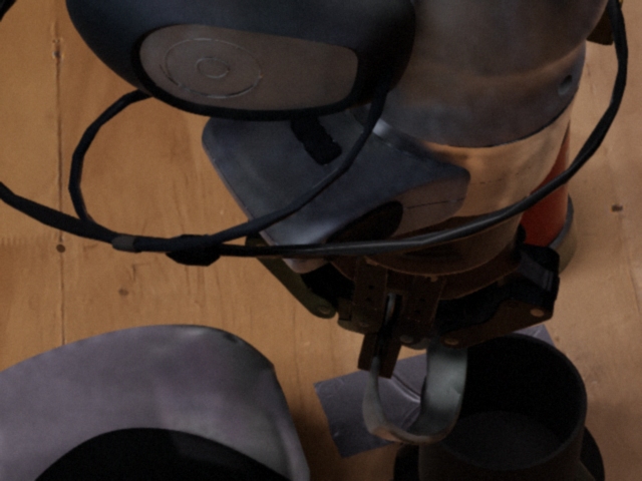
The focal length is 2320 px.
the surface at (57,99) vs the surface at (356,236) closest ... surface at (356,236)
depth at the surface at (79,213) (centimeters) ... 81.5
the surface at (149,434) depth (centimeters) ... 109.6
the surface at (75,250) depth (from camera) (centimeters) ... 125.8
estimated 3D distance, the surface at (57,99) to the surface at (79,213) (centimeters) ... 52.1
